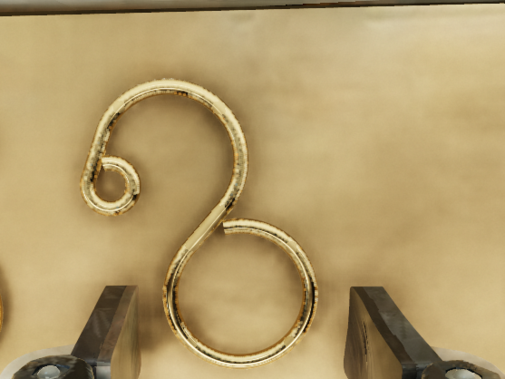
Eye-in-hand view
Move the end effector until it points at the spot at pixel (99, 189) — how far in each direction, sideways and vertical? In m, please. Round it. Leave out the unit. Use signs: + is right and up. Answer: -0.03, 0.03
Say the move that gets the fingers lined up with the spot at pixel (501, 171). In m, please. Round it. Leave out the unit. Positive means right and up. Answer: 0.06, 0.03
